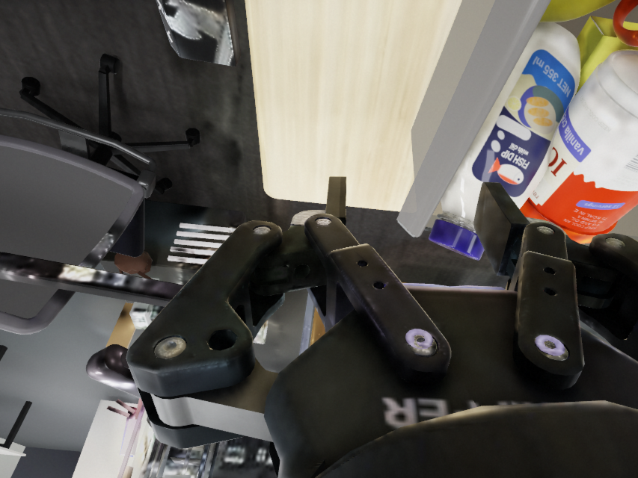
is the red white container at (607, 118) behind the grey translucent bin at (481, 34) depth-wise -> Yes
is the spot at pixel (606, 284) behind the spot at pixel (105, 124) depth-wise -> No
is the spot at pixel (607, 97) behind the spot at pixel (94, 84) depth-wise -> No
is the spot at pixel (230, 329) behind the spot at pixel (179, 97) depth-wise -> No
